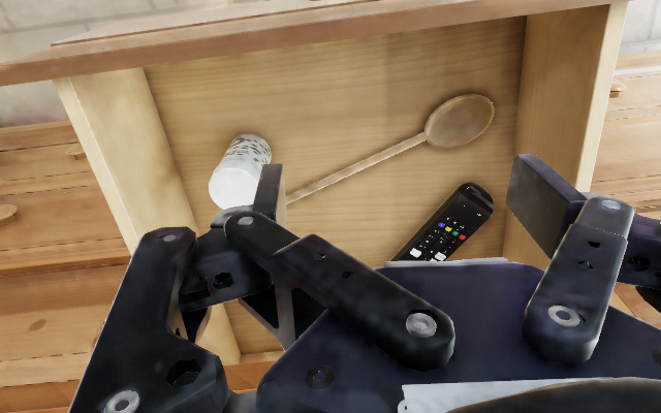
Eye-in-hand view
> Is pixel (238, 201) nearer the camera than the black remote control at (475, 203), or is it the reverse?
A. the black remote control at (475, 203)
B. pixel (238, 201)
B
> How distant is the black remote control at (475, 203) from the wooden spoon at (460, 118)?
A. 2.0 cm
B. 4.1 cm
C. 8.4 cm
C
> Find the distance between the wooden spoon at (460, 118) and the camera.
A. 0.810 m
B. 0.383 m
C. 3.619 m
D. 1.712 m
B
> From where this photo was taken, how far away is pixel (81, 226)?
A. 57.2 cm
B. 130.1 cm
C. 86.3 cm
A
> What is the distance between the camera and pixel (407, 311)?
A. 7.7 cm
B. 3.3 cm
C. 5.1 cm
A
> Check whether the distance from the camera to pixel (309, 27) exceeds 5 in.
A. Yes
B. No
A
